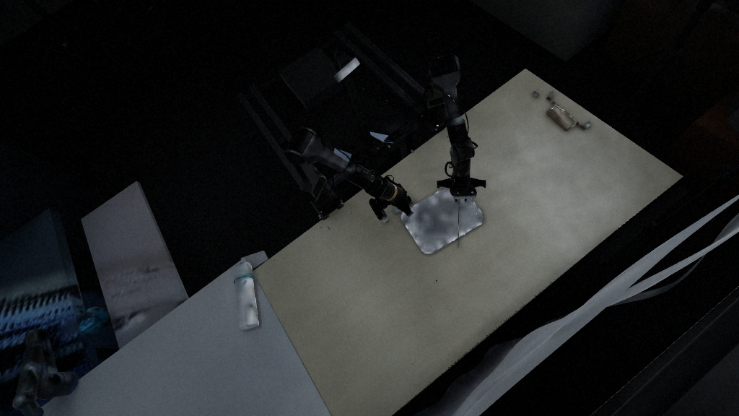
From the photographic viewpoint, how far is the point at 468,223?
1282mm

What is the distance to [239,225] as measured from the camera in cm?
237.4

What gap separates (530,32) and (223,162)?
7.778 feet

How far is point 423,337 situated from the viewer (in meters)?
1.162

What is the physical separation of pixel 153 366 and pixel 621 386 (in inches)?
77.59

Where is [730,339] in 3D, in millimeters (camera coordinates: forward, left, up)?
(245, -249, -91)

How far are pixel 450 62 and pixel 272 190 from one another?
66.32 inches

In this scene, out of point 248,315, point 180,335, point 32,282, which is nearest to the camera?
point 248,315

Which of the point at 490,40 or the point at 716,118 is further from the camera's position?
the point at 490,40

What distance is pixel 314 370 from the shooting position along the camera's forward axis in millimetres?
1190

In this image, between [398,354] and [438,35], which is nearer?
[398,354]

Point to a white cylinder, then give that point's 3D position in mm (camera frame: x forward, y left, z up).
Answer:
[242, 276], at (1303, 464, -250)

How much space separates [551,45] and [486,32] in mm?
471

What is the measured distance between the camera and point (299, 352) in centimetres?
122.3

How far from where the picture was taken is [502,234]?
4.088 feet

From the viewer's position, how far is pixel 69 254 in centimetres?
164.8

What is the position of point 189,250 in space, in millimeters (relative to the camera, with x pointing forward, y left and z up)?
(2376, 1203, -282)

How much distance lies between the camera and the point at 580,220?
1.211m
